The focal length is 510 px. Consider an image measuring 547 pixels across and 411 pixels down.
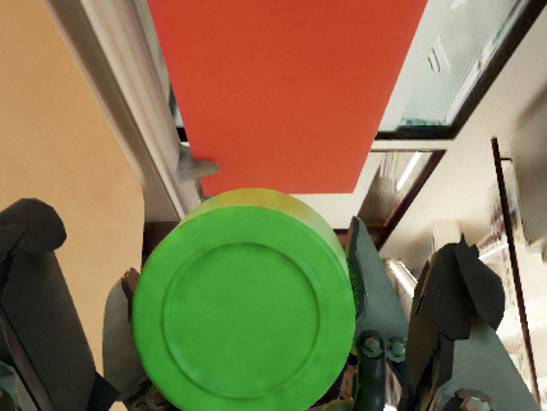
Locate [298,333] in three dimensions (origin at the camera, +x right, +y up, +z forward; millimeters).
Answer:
(6, -30, 119)

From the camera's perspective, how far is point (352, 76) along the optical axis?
68.4cm

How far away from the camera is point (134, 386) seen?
16.8 centimetres

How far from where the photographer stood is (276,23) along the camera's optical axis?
0.593 meters

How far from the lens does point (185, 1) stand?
22.06 inches

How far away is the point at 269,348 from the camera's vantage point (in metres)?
0.119

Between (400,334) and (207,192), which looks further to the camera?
(207,192)

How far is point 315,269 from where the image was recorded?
11.9 centimetres

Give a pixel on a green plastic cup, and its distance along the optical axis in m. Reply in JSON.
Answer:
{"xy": [269, 286], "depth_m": 0.120}

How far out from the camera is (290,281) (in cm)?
12.0

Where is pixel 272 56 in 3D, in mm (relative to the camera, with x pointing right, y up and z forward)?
(-1, 182, 645)

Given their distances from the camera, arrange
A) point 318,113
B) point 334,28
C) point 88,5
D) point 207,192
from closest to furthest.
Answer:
1. point 88,5
2. point 334,28
3. point 318,113
4. point 207,192

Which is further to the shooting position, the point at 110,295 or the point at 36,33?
the point at 36,33

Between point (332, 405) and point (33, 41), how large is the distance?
42.2cm

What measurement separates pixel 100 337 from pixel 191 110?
0.339 meters

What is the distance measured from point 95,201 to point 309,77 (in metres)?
0.315

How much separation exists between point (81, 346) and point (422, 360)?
0.247ft

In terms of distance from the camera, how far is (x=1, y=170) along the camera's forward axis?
0.394 meters
